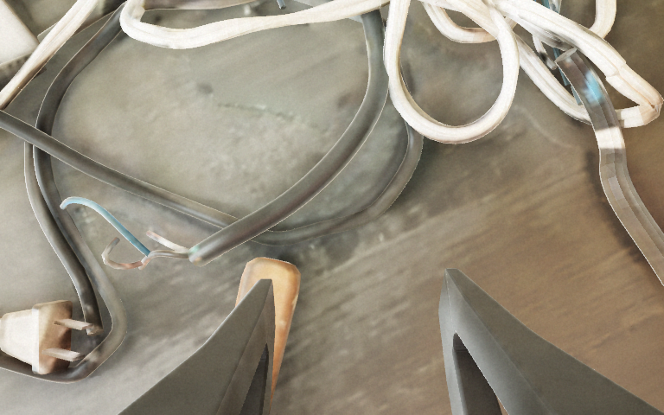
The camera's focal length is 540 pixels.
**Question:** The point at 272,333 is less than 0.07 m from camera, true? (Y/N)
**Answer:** N

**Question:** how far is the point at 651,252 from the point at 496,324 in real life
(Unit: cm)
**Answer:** My estimate is 14.5 cm.

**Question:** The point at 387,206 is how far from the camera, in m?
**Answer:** Somewhere near 0.229 m.

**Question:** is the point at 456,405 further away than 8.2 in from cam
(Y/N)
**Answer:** N

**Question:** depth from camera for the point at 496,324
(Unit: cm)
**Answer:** It's about 9.2 cm away.

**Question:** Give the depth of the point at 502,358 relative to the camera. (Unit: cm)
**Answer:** About 8.4 cm from the camera.

